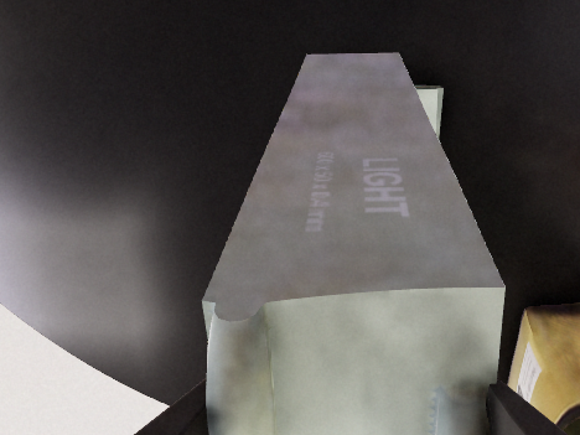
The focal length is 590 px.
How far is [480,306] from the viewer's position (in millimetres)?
98

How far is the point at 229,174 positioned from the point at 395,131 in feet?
0.722

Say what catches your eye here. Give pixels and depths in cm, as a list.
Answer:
- pale green strip (340,402): 10.9 cm

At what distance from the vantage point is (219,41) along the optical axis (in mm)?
356

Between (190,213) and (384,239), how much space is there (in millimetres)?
303

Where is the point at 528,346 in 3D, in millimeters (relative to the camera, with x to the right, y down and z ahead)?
(156, 85, 377)

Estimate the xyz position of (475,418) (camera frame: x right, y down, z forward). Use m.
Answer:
(0.032, 0.035, 0.100)

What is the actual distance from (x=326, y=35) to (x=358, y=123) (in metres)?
0.171

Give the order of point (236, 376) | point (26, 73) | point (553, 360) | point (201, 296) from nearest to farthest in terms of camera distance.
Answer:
point (236, 376) → point (553, 360) → point (26, 73) → point (201, 296)

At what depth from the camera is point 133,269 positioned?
42.9cm

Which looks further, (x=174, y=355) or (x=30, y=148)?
(x=174, y=355)

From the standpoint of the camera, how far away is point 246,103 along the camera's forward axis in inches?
14.55

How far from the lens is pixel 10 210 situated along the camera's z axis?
42.0 cm

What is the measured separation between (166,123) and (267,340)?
0.984ft

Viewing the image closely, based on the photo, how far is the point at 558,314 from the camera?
39.3 centimetres

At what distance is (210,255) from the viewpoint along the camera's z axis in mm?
417

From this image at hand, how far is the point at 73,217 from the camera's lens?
41.7cm

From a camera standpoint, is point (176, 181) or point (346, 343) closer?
point (346, 343)
